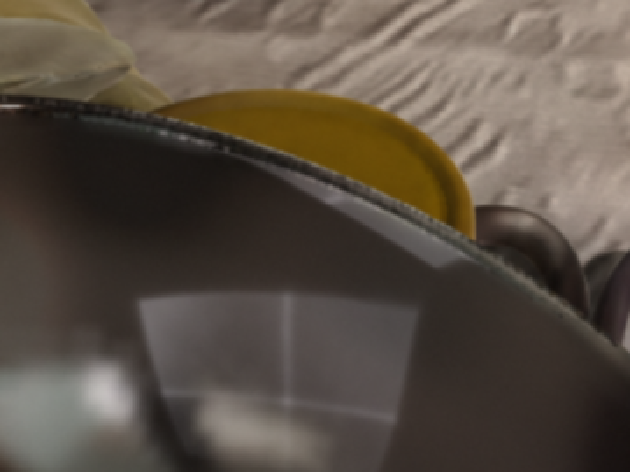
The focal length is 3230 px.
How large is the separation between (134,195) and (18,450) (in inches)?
1.33

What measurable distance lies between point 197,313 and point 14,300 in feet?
0.075

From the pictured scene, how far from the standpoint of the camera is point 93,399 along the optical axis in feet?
1.293

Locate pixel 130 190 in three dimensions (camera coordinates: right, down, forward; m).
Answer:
(-0.022, -0.005, 0.387)

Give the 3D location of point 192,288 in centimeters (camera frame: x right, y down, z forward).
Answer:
(-1.5, 0.6, 39.4)

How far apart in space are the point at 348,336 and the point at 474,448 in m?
0.021

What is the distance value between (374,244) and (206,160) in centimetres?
2.3

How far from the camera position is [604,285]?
509 millimetres

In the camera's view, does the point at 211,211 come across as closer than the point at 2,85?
Yes

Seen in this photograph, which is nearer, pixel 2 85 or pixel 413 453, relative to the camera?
pixel 413 453

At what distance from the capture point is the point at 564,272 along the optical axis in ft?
1.674

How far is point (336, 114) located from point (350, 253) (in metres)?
0.064

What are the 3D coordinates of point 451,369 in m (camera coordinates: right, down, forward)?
(0.017, 0.016, 0.390)

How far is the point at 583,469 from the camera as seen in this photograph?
0.379 m

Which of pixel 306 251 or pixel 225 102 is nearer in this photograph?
pixel 306 251

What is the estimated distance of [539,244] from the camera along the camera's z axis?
0.517 metres

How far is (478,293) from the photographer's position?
1.265ft

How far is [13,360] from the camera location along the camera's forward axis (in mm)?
389

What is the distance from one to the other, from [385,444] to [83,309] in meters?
0.040

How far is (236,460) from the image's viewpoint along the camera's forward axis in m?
0.397

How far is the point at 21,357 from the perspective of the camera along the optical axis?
0.390 m
